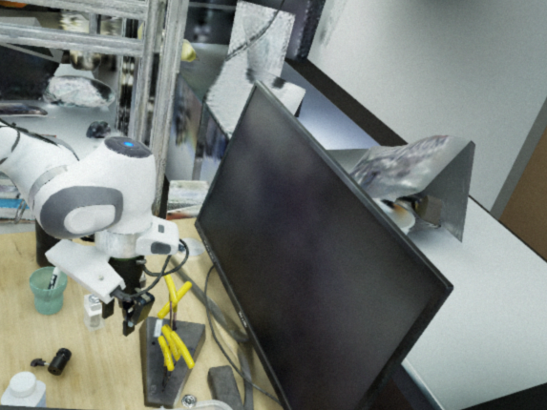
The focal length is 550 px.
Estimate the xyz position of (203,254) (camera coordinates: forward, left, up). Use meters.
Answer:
(1.487, 0.188, -0.133)

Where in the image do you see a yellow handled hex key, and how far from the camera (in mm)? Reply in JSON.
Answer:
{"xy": [181, 348], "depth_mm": 1004}

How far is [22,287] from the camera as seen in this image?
4.129ft

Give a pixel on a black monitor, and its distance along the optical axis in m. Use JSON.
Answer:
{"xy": [276, 255], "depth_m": 1.128}

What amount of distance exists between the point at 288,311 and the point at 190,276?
1.348 ft

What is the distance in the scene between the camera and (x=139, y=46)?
150.7 centimetres

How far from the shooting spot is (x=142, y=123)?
5.355ft

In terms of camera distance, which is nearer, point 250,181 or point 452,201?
point 250,181

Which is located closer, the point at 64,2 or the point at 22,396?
the point at 22,396

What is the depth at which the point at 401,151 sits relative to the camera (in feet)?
5.658

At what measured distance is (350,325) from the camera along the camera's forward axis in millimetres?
919

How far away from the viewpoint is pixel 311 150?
3.518 ft

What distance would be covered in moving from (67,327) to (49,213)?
54.8 cm

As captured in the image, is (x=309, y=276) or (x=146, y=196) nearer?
(x=146, y=196)

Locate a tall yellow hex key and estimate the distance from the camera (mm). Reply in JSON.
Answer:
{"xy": [169, 283], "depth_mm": 1036}

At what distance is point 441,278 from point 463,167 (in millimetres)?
904

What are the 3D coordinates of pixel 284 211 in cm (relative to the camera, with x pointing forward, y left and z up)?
(112.3, -2.4, -1.3)

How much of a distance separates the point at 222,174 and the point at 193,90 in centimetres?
146.9

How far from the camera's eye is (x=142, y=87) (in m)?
1.567

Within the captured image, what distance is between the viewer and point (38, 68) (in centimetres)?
200.1
